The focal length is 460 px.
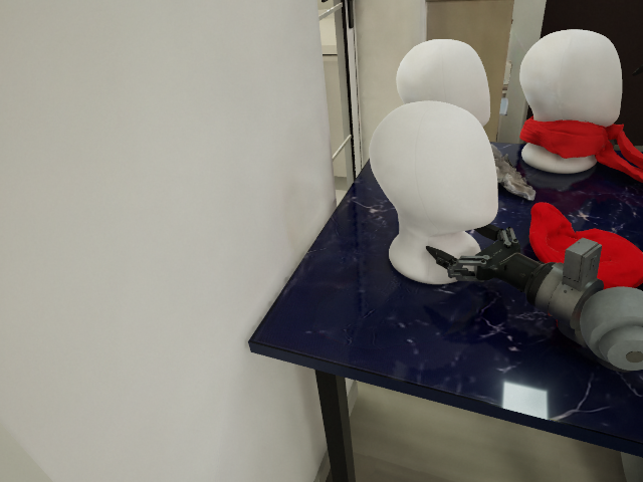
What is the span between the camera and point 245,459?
82.5cm

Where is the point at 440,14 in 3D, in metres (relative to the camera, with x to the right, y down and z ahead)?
(0.441, -0.840, 1.697)

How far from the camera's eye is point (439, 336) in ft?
2.28

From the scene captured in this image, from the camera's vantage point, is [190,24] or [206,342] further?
[206,342]

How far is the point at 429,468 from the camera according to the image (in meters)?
1.29

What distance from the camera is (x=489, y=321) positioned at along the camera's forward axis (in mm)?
710

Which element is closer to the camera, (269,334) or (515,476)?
(269,334)

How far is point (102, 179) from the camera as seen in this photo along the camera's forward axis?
445 mm

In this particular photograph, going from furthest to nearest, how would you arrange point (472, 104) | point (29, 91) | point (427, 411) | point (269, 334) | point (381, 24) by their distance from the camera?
point (381, 24), point (427, 411), point (472, 104), point (269, 334), point (29, 91)

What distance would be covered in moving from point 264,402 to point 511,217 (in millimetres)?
609

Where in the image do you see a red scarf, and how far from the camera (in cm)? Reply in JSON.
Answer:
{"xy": [587, 140], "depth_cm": 98.9}

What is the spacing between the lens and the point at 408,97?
1015 mm

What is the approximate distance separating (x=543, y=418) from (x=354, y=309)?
1.016 feet

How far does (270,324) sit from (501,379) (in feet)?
1.17

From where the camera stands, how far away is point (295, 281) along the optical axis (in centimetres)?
83.0

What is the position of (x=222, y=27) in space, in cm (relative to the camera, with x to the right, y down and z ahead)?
(-12.7, -27.3, 58.6)

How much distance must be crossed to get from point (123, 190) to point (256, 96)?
29.1 centimetres

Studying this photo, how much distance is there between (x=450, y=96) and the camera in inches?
38.33
